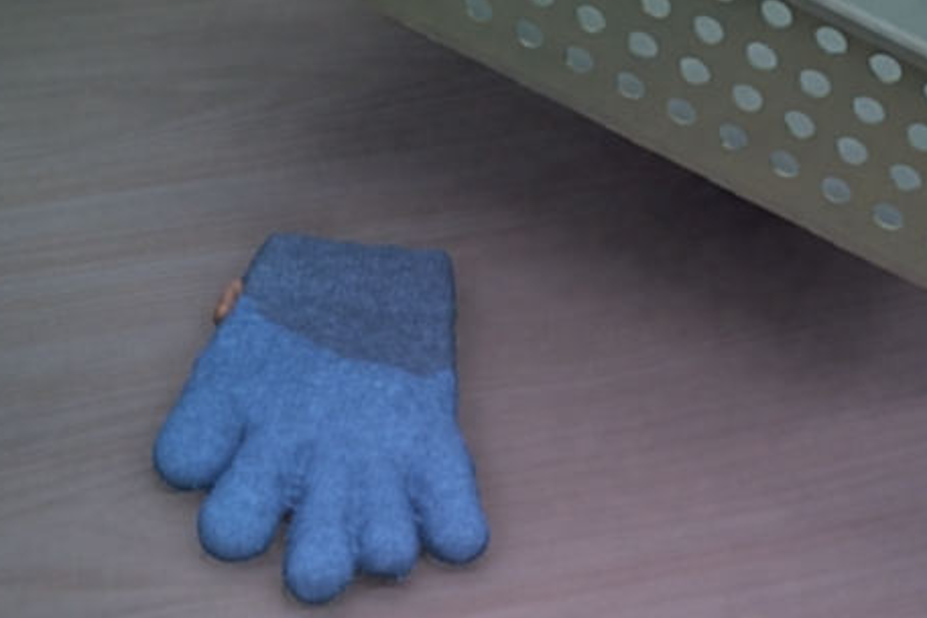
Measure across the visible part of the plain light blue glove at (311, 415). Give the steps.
Physical span: about 8.2 cm
Opposite edges: (156, 436), (459, 396)
Apparent span = sqrt((459 - 156)^2 + (436 - 396)^2) = 306 px
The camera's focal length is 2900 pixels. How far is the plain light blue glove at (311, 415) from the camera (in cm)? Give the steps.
Depth = focal length * physical span / apparent span = 2900 * 8.2 / 306 = 77.7 cm
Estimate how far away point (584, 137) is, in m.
0.886
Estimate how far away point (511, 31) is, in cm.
75.1
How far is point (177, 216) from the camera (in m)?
0.829
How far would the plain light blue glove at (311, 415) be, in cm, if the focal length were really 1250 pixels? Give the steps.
Depth = focal length * physical span / apparent span = 1250 * 8.2 / 306 = 33.5 cm
